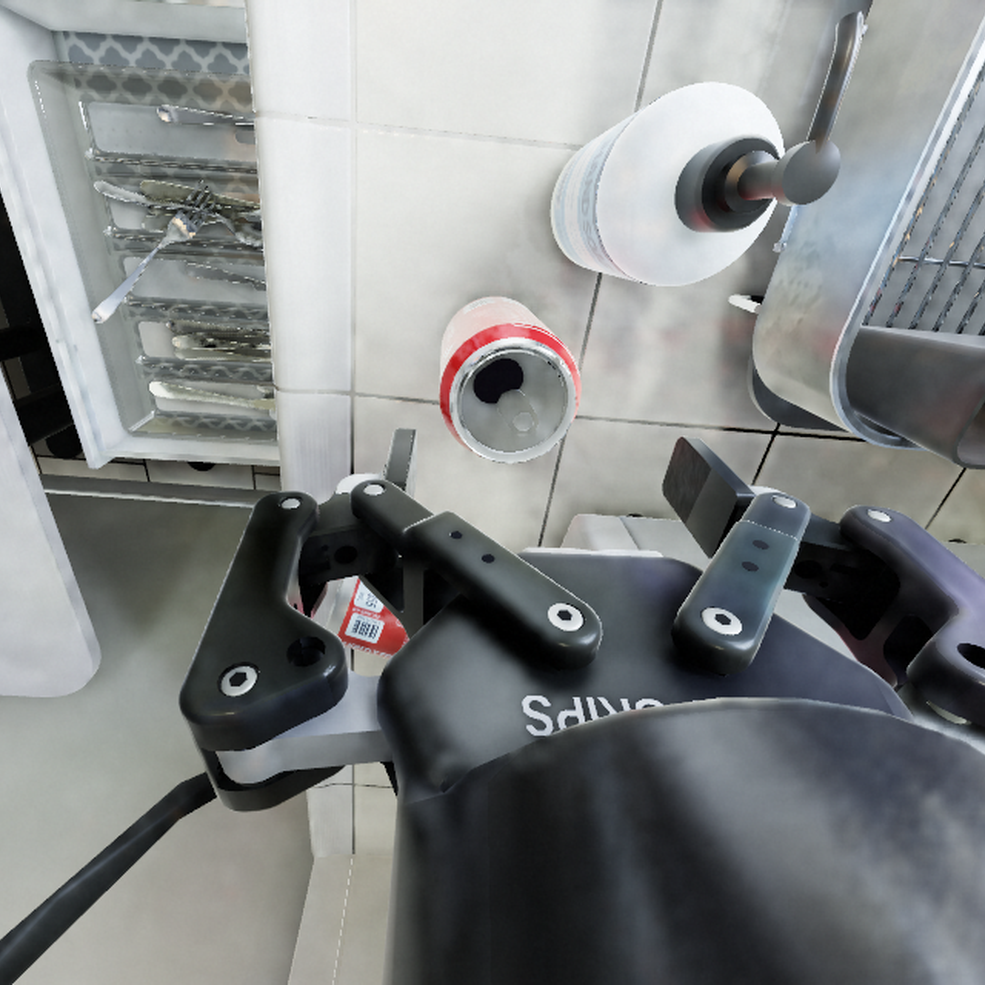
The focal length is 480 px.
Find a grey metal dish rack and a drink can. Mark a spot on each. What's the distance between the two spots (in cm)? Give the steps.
Grey metal dish rack: at (908, 60), depth ~ 17.9 cm
Drink can: at (520, 391), depth ~ 21.1 cm
Difference across the image ~ 18.1 cm
Depth difference = 21.1 - 17.9 = 3.2 cm
Distance = sqrt(difference across the image**2 + depth difference**2) = sqrt(18.1**2 + 3.2**2) = 18.4 cm
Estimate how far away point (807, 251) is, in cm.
22.2
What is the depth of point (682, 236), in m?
0.175
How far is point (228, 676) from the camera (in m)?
0.072
